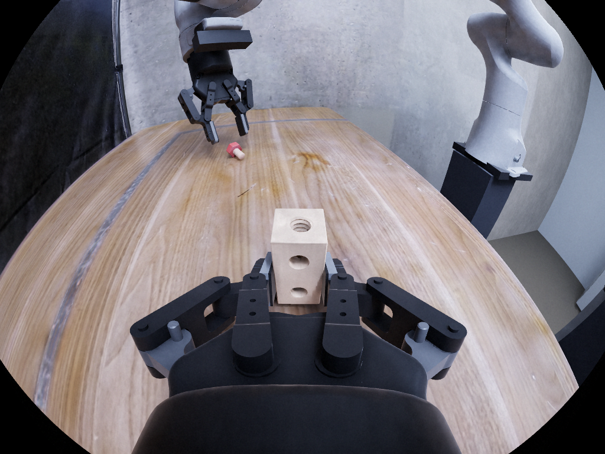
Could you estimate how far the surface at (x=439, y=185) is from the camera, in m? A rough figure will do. Around 1.07 meters
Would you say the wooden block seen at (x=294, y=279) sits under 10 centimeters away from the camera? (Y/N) N
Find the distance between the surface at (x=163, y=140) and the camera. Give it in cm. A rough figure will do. Around 49 centimeters
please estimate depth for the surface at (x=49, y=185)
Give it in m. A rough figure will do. Around 0.28 meters
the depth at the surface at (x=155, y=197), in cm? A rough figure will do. Around 27 centimeters
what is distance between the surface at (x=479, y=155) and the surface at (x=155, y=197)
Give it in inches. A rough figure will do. Around 25 inches
